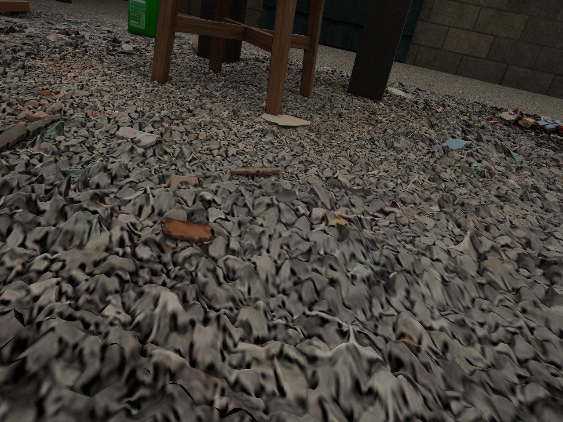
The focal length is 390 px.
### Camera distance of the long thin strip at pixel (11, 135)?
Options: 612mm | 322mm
612mm

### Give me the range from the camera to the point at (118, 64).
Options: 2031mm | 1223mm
1223mm

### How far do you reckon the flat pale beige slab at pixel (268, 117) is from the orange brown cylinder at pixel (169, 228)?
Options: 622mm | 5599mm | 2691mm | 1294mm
622mm

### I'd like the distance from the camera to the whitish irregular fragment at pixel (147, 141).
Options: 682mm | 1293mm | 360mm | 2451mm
682mm

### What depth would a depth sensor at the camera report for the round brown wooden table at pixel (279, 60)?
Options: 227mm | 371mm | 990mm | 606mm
990mm

